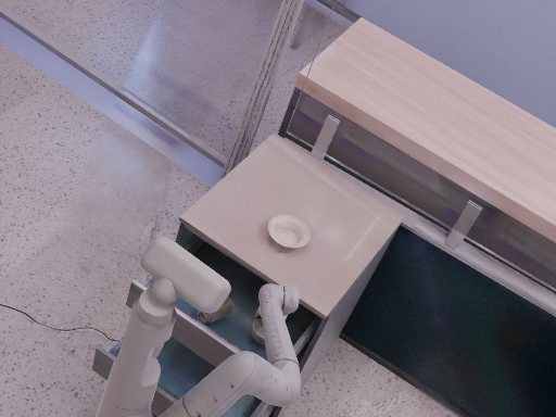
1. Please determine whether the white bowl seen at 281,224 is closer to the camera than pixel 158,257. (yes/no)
no
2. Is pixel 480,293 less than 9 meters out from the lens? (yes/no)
yes
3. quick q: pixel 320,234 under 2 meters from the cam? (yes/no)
no
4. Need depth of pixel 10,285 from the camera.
approx. 3.80 meters
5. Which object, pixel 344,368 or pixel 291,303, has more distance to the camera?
pixel 344,368
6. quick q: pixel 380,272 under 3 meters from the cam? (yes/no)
no
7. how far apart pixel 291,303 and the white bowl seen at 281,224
approx. 0.47 meters
